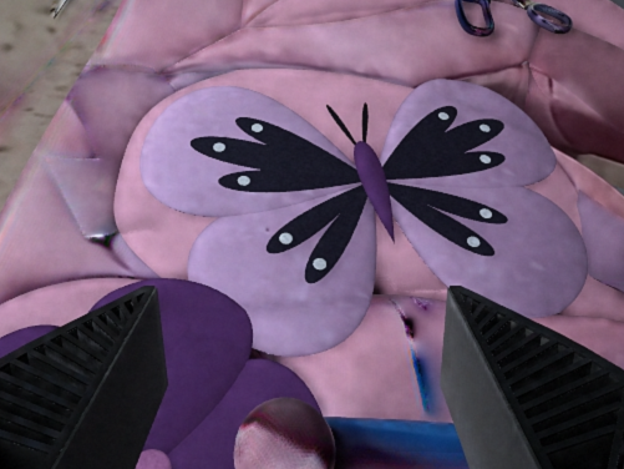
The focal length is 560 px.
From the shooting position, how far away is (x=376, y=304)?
403 millimetres

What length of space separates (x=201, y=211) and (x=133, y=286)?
7.9cm

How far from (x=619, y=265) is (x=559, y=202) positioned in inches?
2.96

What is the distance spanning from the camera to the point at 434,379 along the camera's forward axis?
366mm

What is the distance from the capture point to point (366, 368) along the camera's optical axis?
14.47 inches

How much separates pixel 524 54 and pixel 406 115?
0.603 feet

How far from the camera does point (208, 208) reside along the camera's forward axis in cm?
43.8

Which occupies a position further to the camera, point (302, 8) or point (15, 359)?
point (302, 8)

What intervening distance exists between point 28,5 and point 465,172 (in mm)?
591

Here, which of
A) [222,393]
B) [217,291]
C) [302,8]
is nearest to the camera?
[222,393]

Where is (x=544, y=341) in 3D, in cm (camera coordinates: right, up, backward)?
(4.4, -2.0, -10.7)

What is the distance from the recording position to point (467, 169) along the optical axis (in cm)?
48.9

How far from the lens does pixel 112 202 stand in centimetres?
44.6

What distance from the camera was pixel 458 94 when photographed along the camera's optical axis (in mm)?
562

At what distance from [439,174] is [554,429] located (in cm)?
41.3

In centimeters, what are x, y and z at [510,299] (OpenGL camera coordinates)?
(14.6, -4.8, -41.3)

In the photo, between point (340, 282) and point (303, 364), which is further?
point (340, 282)

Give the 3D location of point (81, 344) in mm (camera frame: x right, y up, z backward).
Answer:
(-43, -20, -105)

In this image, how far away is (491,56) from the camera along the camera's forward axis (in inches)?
23.23

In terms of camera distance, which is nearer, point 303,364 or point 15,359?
point 15,359

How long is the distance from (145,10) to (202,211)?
27.5cm

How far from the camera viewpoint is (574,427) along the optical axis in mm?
85

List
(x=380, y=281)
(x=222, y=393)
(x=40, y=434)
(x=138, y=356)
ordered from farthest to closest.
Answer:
(x=380, y=281) → (x=222, y=393) → (x=138, y=356) → (x=40, y=434)
